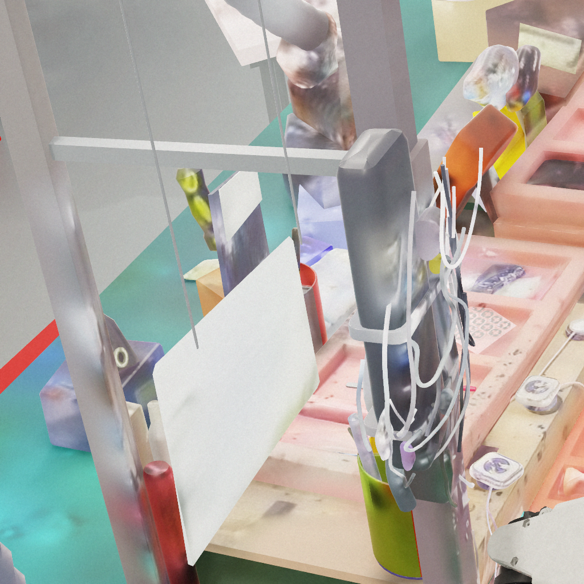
delta depth point (x=534, y=49) vs point (x=272, y=472)? Answer in a sentence.
Answer:
The camera's distance to point (x=534, y=49) is greater than its distance to point (x=272, y=472) by 0.45 meters.
delta depth point (x=499, y=272) vs point (x=382, y=488)? Answer in a sentence.
Answer:
The camera's distance to point (x=499, y=272) is greater than its distance to point (x=382, y=488) by 0.44 meters.
hey which is further back, point (x=357, y=539) or point (x=215, y=304)
Answer in a sentence.
Answer:
Comparing point (x=215, y=304) and point (x=357, y=539), the more distant object is point (x=215, y=304).
Find out if point (x=478, y=359) is farther than 4 meters from the camera
Write 1 for yes and 0 for no.
Answer:
0
